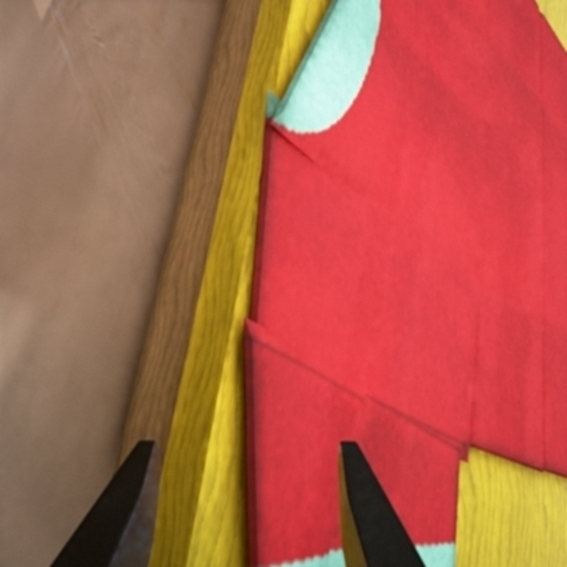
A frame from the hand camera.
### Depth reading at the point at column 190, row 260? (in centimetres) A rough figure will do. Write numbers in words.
twenty-four centimetres

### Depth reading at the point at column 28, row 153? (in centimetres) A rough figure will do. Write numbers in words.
twenty-two centimetres

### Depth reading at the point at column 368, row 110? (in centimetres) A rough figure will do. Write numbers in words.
twenty-three centimetres

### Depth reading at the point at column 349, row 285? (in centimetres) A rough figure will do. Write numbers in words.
twenty centimetres

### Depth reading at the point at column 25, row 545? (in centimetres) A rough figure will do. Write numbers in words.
twenty centimetres

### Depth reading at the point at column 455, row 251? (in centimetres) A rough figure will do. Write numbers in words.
twenty-six centimetres

